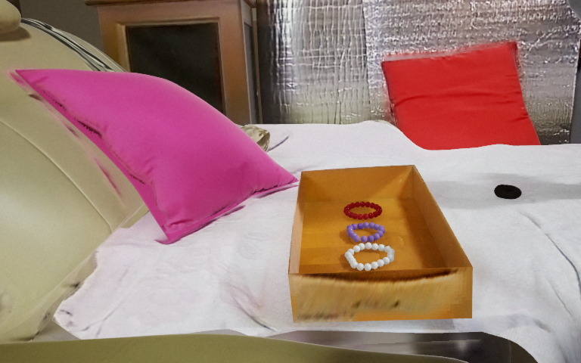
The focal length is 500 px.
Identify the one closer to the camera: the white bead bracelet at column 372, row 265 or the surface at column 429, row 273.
The surface at column 429, row 273.
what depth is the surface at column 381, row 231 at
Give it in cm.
75.3 cm.
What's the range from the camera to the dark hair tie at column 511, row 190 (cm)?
93.1 cm.
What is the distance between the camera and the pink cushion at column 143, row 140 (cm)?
84.0 cm.
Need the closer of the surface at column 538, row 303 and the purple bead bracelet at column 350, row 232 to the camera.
The surface at column 538, row 303.
